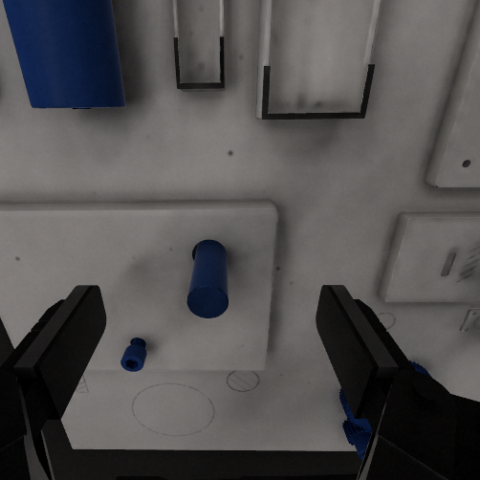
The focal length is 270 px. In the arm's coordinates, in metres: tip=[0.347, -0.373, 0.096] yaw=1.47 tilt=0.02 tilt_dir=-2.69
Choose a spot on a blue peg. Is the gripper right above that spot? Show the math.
Blue peg: at (212, 260)
Spot straight below the gripper: (214, 248)
Gap right in the image ~ 0.000 m
Gap up in the image ~ 0.011 m (measured in the arm's xy plane; from this camera angle, the point appears below the landing spot)
Image right, in the arm's axes = (cos(yaw), sin(yaw)) = (cos(1.47), sin(1.47)) = (0.101, 0.995)
Image up, in the arm's axes = (-sin(yaw), cos(yaw)) = (-0.995, 0.101)
Move = gap right * image right + gap up * image up = 0.000 * (0.101, 0.995) + 0.011 * (-0.995, 0.101) = (-0.011, 0.001) m
Goal = tip + move = (0.347, -0.373) + (-0.011, 0.001) = (0.336, -0.372) m
Length of the move = sqrt((-0.011)**2 + 0.001**2) = 0.011 m
Lined up (within 0.02 m)? 0.011 < 0.02, so yes
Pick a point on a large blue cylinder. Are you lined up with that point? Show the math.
Large blue cylinder: at (54, 29)
Spot straight below the gripper: (214, 248)
Gap right in the image ~ -0.046 m
Gap up in the image ~ 0.092 m
Image right, in the arm's axes = (cos(yaw), sin(yaw)) = (cos(1.47), sin(1.47)) = (0.101, 0.995)
Image up, in the arm's axes = (-sin(yaw), cos(yaw)) = (-0.995, 0.101)
Move = gap right * image right + gap up * image up = -0.046 * (0.101, 0.995) + 0.092 * (-0.995, 0.101) = (-0.096, -0.036) m
Goal = tip + move = (0.347, -0.373) + (-0.096, -0.036) = (0.251, -0.409) m
Length of the move = sqrt((-0.096)**2 + (-0.036)**2) = 0.103 m
Lined up (within 0.02 m)? 0.103 >= 0.02, so no
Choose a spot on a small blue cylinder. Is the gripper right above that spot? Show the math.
Small blue cylinder: at (134, 361)
Spot straight below the gripper: (214, 248)
Gap right in the image ~ -0.044 m
Gap up in the image ~ -0.060 m
Image right, in the arm's axes = (cos(yaw), sin(yaw)) = (cos(1.47), sin(1.47)) = (0.101, 0.995)
Image up, in the arm's axes = (-sin(yaw), cos(yaw)) = (-0.995, 0.101)
Move = gap right * image right + gap up * image up = -0.044 * (0.101, 0.995) + (-0.060) * (-0.995, 0.101) = (0.055, -0.050) m
Goal = tip + move = (0.347, -0.373) + (0.055, -0.050) = (0.402, -0.423) m
Length of the move = sqrt(0.055**2 + (-0.050)**2) = 0.074 m
Lined up (within 0.02 m)? 0.074 >= 0.02, so no
